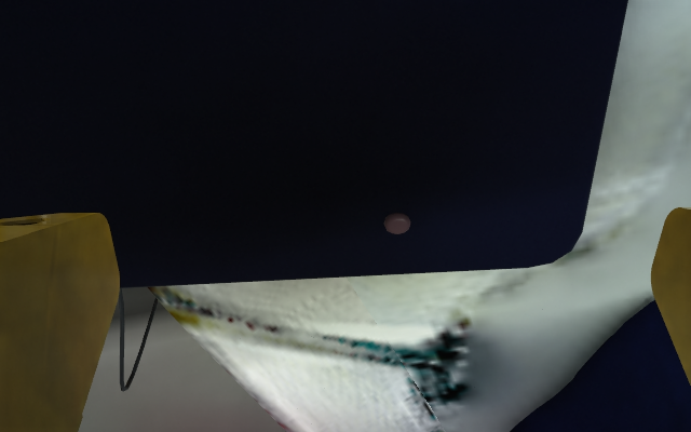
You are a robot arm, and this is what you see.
Operator: I'm aiming for the spot at 618,254: left or right from here? Reply in plain English.
Robot: I'm going with right.
Operator: left or right of the gripper, the spot at 81,11? Reply in plain English.
Robot: Confirmed: left.
Operator: do i go right to grab the spot at 214,152?
Robot: No.
Operator: What's the forward offset of the spot at 618,254 from the fingertips along the tool axis? [inches] Reply in plain English.
Robot: 2.7 inches.
Operator: What forward advance puts the fingertips level with the spot at 81,11? [inches] Reply in plain English.
Robot: The spot at 81,11: 1.8 inches.
